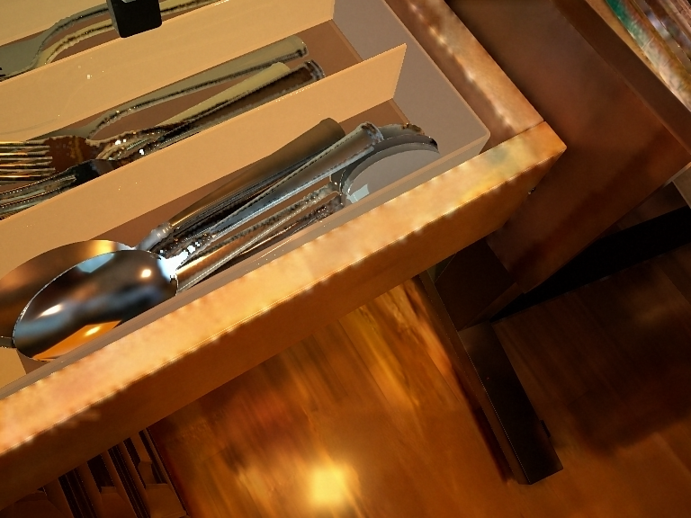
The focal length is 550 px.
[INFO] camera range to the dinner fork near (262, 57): 33.1cm.
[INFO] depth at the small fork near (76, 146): 28.9cm.
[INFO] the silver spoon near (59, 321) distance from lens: 23.0cm.
